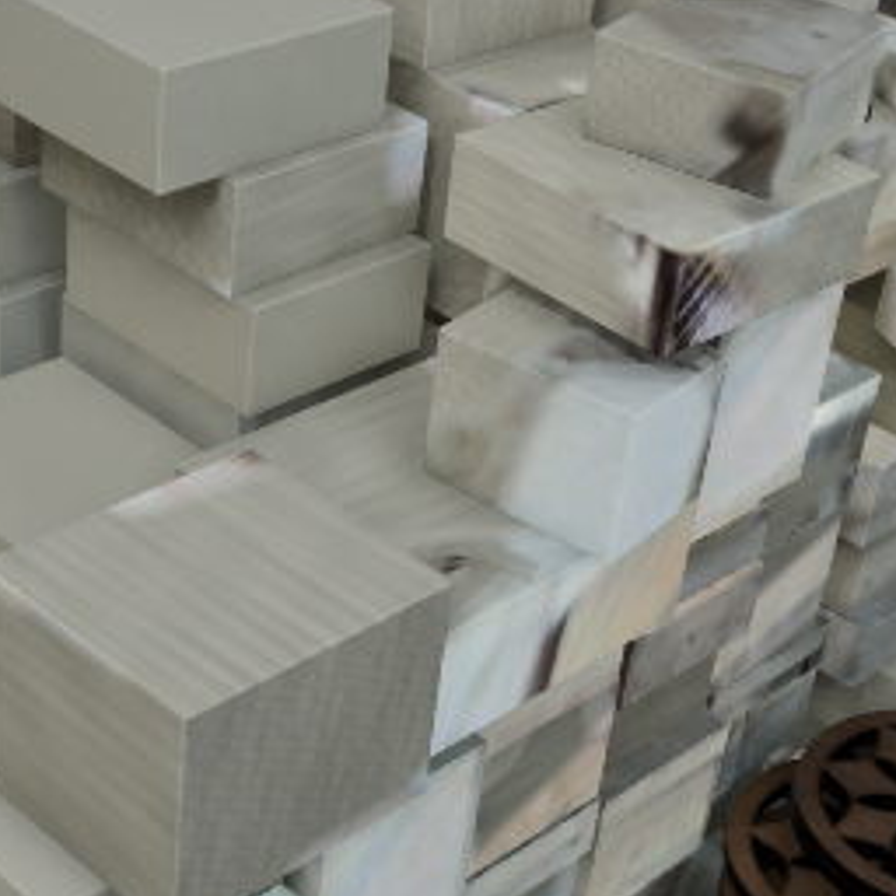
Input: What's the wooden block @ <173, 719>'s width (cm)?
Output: It measures about 14.2 centimeters.
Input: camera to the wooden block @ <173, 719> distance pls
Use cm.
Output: Its depth is about 57.8 centimeters.
